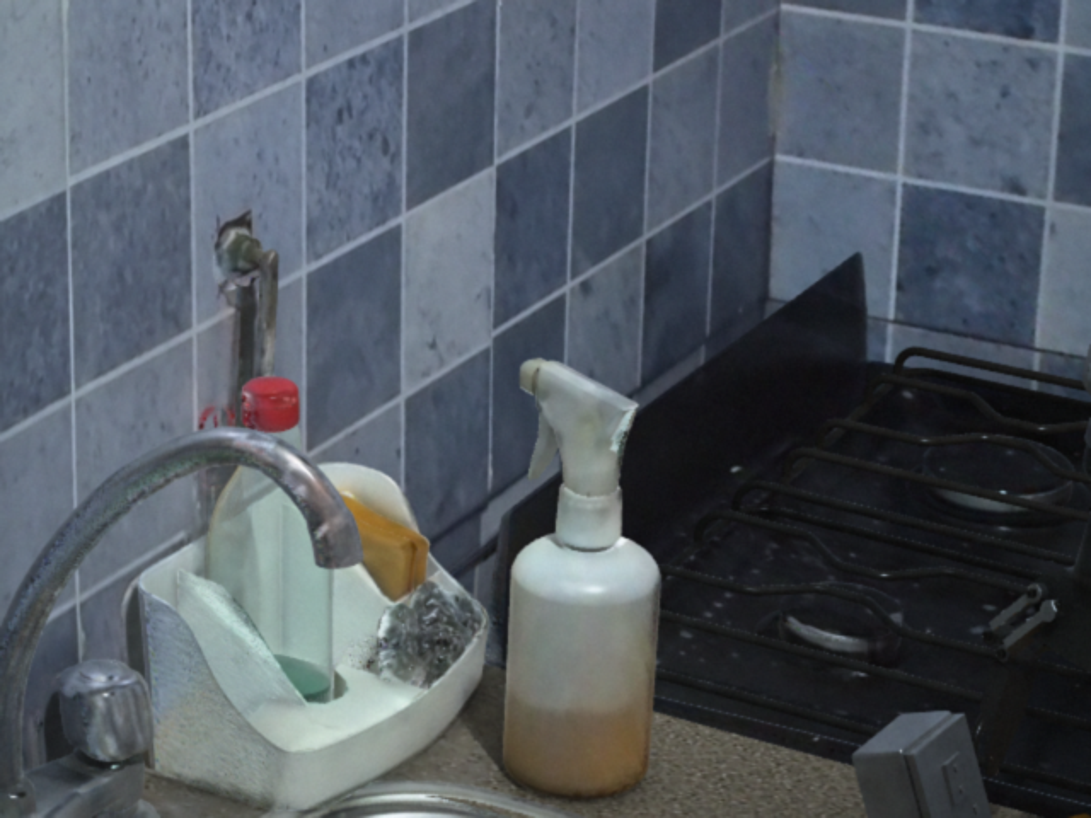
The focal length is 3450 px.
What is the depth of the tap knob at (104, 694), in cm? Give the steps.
True size ≈ 5.2 cm
Endpoints: (100, 659), (112, 761)
Size in the image = √((112 - 100)² + (761 - 659)²) = 103 px
Distance = focal length · true size / size in the image = 3450 · 5.2 / 103 = 174.2 cm
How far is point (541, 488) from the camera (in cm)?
204.5
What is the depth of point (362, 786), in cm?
182.5
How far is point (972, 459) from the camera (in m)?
2.309
